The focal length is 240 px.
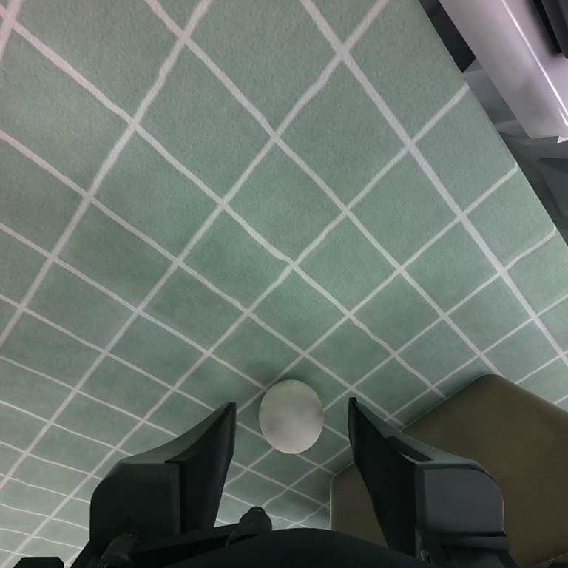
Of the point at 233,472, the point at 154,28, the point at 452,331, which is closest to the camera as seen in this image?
the point at 154,28

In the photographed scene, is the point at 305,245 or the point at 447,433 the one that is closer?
the point at 305,245

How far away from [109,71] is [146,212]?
54mm

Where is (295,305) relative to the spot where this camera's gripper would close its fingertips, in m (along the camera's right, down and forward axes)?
(0.003, -0.067, 0.008)

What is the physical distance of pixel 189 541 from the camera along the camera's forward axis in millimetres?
56

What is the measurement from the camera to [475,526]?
6.6cm

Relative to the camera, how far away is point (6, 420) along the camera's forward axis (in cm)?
16.3

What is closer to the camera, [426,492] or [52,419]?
[426,492]

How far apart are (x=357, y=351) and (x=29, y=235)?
19.2cm

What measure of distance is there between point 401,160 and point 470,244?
0.063m

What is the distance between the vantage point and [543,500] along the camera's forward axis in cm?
10.9

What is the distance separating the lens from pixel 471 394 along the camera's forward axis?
16.6 centimetres

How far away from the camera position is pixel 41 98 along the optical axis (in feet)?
0.314

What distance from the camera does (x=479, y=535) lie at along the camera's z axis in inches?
2.54

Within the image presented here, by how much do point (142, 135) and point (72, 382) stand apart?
6.19 inches

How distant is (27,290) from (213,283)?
0.325 feet

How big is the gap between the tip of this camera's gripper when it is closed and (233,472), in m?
0.115

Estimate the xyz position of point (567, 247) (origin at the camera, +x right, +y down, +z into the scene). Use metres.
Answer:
(0.166, -0.021, 0.138)

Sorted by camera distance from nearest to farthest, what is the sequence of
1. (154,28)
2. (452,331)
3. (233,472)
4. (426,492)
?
(426,492) < (154,28) < (452,331) < (233,472)

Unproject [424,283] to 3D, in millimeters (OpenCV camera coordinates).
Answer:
(84, 0, 140)

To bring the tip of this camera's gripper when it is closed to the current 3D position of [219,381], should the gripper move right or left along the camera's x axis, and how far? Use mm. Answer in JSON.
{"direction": "left", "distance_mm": 48}

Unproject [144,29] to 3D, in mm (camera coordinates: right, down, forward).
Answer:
(-53, -97, 90)

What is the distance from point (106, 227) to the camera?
0.117 m

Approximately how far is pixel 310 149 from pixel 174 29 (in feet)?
0.220

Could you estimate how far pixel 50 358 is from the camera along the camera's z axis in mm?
145

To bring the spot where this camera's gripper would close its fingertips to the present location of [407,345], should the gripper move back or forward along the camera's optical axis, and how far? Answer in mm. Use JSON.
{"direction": "forward", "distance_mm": 26}

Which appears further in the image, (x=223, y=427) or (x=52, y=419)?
(x=52, y=419)
